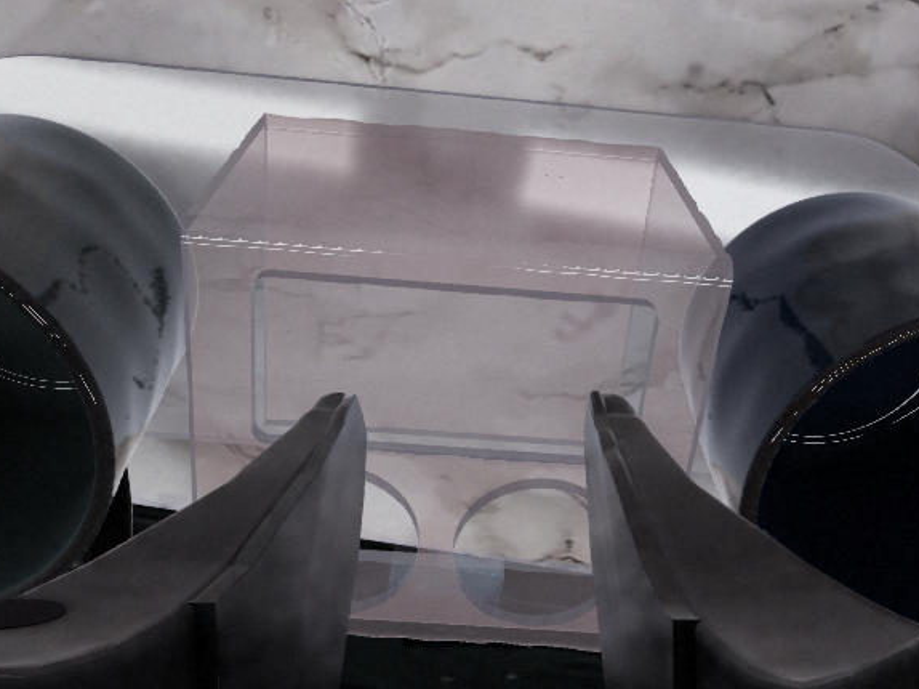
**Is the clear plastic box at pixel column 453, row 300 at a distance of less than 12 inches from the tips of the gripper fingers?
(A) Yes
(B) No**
(A)

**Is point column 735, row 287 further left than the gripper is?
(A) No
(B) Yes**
(A)

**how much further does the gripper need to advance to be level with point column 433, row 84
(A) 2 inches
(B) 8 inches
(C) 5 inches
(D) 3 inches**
(C)

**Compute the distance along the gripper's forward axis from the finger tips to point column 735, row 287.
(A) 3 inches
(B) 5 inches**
(A)

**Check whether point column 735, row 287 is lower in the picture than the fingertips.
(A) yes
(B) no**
(B)

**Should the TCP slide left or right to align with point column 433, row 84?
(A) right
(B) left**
(B)

